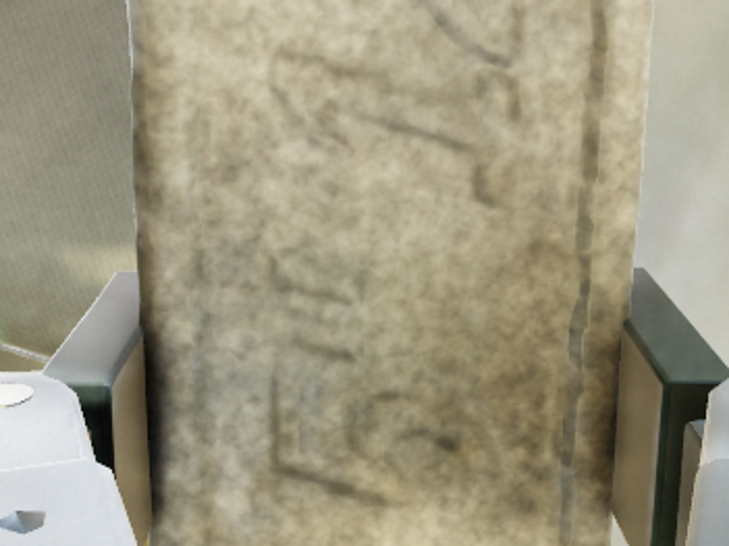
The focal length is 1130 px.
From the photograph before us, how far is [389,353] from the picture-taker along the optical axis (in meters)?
0.116

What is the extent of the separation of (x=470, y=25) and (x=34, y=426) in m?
0.055

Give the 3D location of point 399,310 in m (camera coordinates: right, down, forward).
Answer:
(0.004, 0.004, 0.114)

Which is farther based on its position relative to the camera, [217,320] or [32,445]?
[217,320]

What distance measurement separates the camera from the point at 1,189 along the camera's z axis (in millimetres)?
284

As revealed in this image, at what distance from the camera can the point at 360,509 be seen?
12.0 centimetres

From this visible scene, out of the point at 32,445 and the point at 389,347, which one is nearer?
the point at 32,445

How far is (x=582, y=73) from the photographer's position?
0.361 ft

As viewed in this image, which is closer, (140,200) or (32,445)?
(32,445)

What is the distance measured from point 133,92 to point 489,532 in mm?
59

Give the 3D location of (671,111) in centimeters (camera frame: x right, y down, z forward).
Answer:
(13.1, -6.9, 48.5)

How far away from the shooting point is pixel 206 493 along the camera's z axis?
0.386 ft

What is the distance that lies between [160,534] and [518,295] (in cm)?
4.5

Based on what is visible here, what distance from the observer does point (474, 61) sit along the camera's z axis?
0.109 meters

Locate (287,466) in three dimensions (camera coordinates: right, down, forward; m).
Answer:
(-0.008, 0.020, 0.118)

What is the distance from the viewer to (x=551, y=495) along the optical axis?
12.1cm

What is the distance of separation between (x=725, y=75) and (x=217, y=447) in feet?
1.253

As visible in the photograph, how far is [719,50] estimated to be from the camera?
46.0 centimetres

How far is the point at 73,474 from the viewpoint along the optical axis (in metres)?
0.069

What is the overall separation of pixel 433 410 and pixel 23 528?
0.059 m
